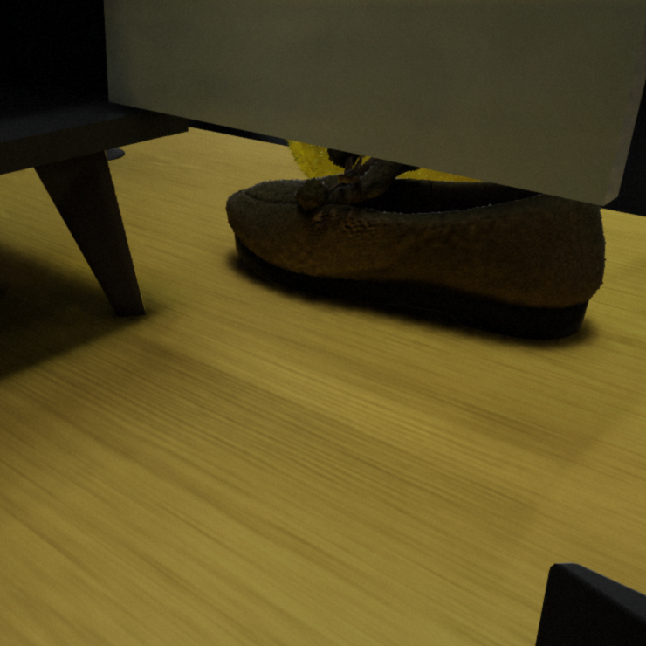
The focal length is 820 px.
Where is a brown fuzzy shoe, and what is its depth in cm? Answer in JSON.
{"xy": [556, 270], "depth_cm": 43.9}
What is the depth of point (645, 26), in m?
0.260
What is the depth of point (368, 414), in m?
0.400
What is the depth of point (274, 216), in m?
0.521
